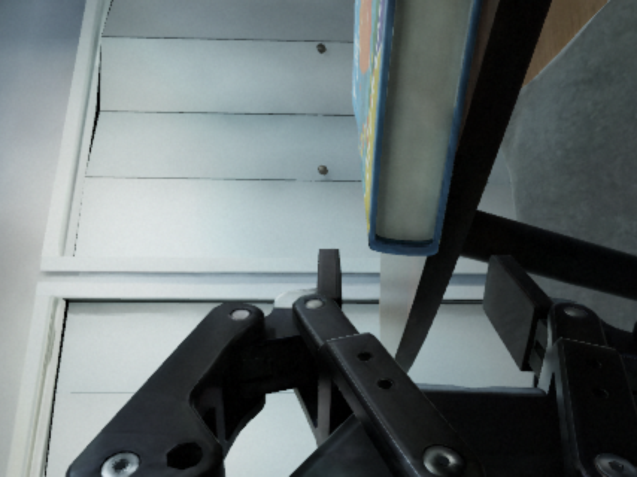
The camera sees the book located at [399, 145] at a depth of 18.0cm.
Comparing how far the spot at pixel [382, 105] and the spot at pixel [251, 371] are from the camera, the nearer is the spot at pixel [251, 371].
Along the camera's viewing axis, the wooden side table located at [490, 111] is 16.5cm out.
